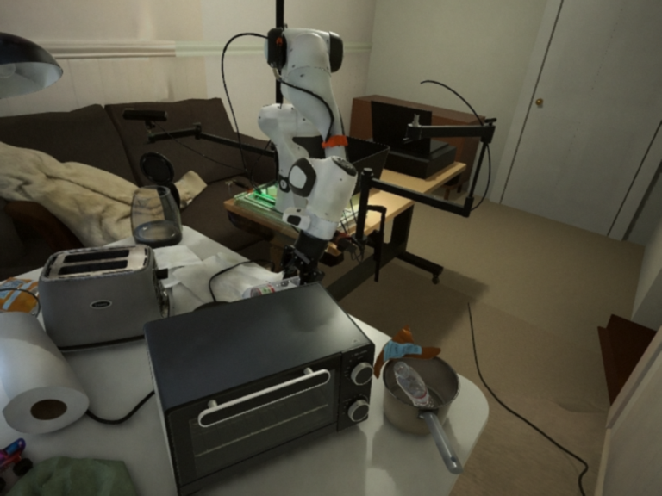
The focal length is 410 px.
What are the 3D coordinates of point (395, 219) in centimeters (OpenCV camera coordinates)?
(39.8, -17.9, 251.1)

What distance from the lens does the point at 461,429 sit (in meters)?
0.819

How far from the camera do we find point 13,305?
1002mm

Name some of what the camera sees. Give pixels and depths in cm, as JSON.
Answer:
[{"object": "crumpled white paper", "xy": [192, 279], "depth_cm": 116.5}, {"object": "toy monster truck", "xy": [15, 449], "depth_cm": 67.7}, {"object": "grey toaster oven", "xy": [303, 378], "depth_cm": 62.8}, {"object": "silver toaster", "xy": [103, 291], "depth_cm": 87.1}, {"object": "dark reddish-brown cushion", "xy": [54, 238], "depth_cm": 173.3}]

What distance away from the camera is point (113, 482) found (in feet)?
2.122

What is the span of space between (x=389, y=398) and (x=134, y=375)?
1.790 ft

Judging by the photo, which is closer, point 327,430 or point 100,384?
point 327,430

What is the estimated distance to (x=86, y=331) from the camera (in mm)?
894

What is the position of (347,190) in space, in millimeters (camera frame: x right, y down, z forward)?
(38, -128, 906)

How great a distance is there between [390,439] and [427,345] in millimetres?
1380

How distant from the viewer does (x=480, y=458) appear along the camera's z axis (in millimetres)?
1576

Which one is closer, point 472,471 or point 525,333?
point 472,471

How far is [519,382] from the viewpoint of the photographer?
1931 millimetres

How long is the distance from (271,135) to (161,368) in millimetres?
962

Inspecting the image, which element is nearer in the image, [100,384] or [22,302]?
[100,384]

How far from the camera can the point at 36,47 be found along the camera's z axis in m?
0.831

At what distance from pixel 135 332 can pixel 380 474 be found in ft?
2.020

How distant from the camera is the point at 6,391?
68.1 centimetres
